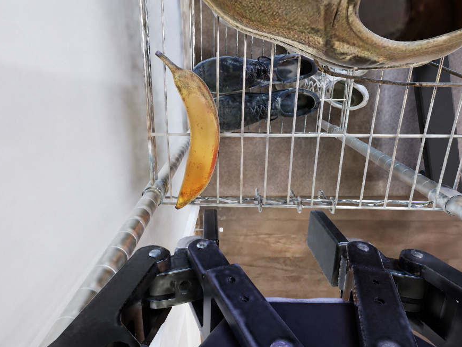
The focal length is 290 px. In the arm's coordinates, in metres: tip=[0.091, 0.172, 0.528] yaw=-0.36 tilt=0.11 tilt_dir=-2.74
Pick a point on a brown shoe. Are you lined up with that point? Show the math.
Brown shoe: at (384, 6)
Where the gripper would land: (241, 106)
Error right in the image ≈ 0.115 m
Error up in the image ≈ 0.144 m
Image right, in the arm's axes = (cos(yaw), sin(yaw)) = (cos(-0.36), sin(-0.36)) = (0.936, -0.352)
Image up, in the arm's axes = (-sin(yaw), cos(yaw)) = (0.352, 0.936)
Move = error right × image right + error up × image up = 0.115 × (0.936, -0.352) + 0.144 × (0.352, 0.936) = (0.158, 0.094) m
Goal = tip + move = (0.091, 0.172) + (0.158, 0.094) = (0.249, 0.266) m
Length of the move = √(0.158² + 0.094²) = 0.184 m
Lined up (within 0.02 m)? 0.184 ≥ 0.02, so no
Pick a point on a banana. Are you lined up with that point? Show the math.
Banana: at (199, 155)
Where the gripper would land: (241, 106)
Error right in the image ≈ -0.055 m
Error up in the image ≈ -0.009 m
Image right, in the arm's axes = (cos(yaw), sin(yaw)) = (cos(-0.36), sin(-0.36)) = (0.936, -0.352)
Image up, in the arm's axes = (-sin(yaw), cos(yaw)) = (0.352, 0.936)
Move = error right × image right + error up × image up = -0.055 × (0.936, -0.352) + (-0.009) × (0.352, 0.936) = (-0.055, 0.011) m
Goal = tip + move = (0.091, 0.172) + (-0.055, 0.011) = (0.036, 0.183) m
Length of the move = √((-0.055)² + 0.011²) = 0.056 m
Lined up (within 0.02 m)? 0.056 ≥ 0.02, so no
